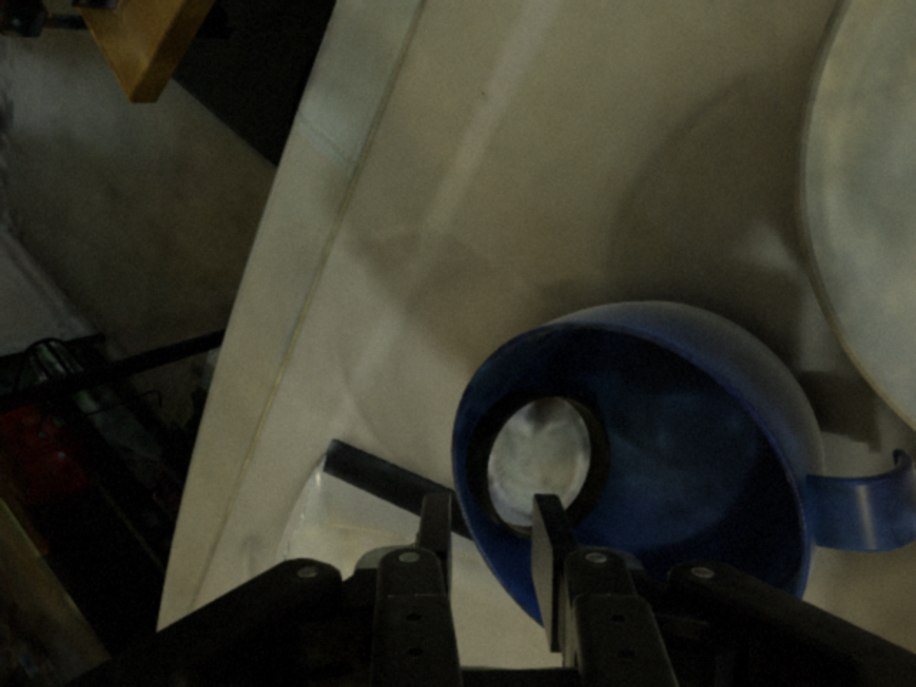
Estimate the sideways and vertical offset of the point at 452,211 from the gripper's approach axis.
left 1.0 centimetres; up 8.4 centimetres
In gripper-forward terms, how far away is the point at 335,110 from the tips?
12.2 centimetres
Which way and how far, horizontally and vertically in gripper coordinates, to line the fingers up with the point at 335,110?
left 5.8 centimetres; up 12.5 centimetres
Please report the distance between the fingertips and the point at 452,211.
12.9 centimetres
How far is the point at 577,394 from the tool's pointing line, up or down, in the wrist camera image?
up 2.0 centimetres
